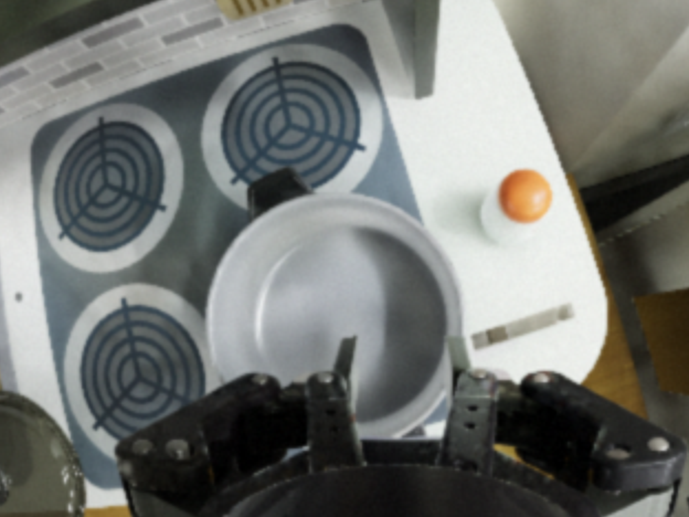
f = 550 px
1. The white shaker near (517, 208) sits on which side of the fingers, left or right?
Right
2. The dark lid near (29, 515) sits on which side of the fingers, left or right?
Left
3. The spot at (129, 246) sits on which side of the fingers, left or right?
Left
4. The spot at (314, 334) sits on which side of the fingers, left or right?
Left
5. The spot at (164, 359) sits on which side of the fingers, left or right?
Left
6. wrist view, how much up or down to line the jaws with the white shaker near (517, 208)?
52 mm up
7. How far is the white shaker near (517, 208) from me, looking through this camera?
264 mm
